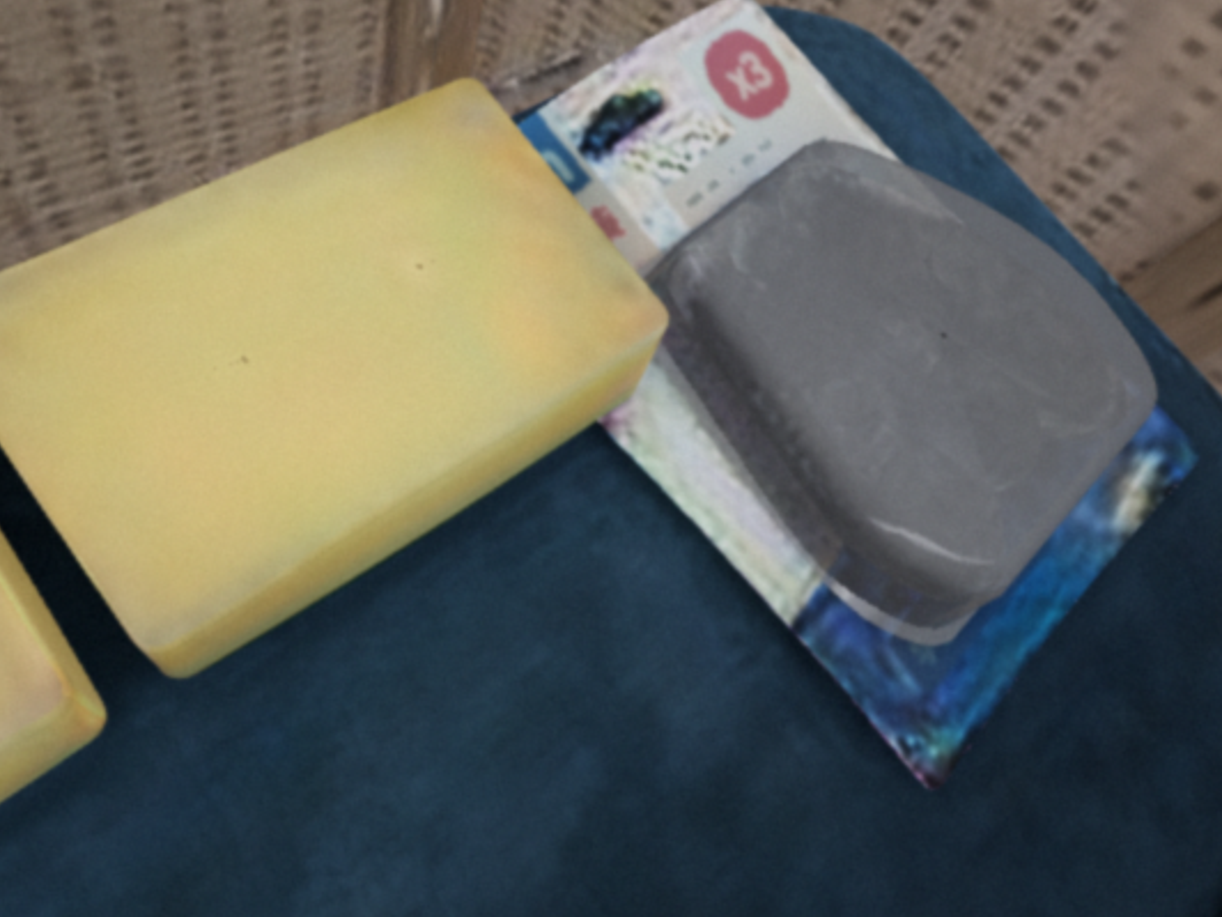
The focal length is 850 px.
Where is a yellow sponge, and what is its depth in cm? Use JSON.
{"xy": [375, 311], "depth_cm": 14.4}
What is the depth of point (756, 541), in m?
0.18
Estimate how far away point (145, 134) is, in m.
0.55
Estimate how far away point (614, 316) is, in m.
0.15
